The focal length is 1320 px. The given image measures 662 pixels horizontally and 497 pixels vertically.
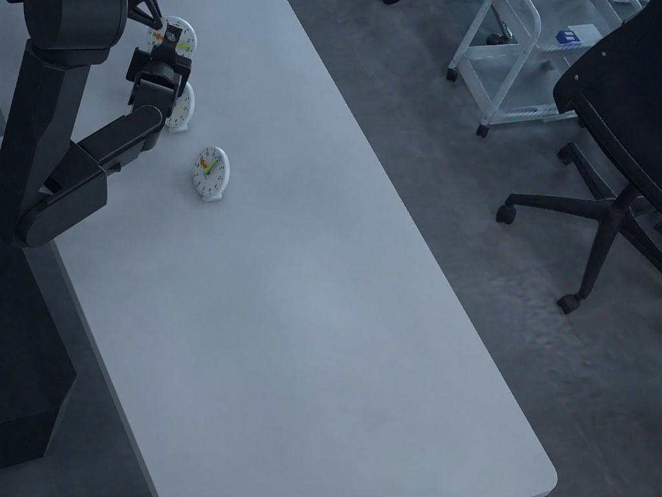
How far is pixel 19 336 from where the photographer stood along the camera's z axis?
2.69 metres

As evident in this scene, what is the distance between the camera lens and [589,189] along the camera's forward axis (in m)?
3.77

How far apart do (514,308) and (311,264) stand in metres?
1.26

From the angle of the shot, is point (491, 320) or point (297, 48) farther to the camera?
point (491, 320)

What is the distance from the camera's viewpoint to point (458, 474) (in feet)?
7.34

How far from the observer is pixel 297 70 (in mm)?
2712

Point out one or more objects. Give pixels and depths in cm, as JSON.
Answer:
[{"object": "white teaching clock", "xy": [204, 176], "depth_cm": 241.1}]

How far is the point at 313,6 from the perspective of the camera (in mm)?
4027

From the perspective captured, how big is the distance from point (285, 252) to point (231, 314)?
188 millimetres

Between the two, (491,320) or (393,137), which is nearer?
(491,320)

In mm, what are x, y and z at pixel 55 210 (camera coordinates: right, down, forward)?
(-424, -58, 2026)

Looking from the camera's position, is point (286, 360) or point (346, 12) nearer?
point (286, 360)

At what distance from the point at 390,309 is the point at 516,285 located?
49.47 inches

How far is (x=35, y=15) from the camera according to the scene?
1.84 meters

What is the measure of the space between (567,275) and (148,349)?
5.884 ft

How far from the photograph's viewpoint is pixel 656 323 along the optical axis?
3.69 meters

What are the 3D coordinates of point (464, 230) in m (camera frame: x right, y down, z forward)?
(0.372, -0.049, 3.660)

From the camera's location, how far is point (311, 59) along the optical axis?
9.013 ft
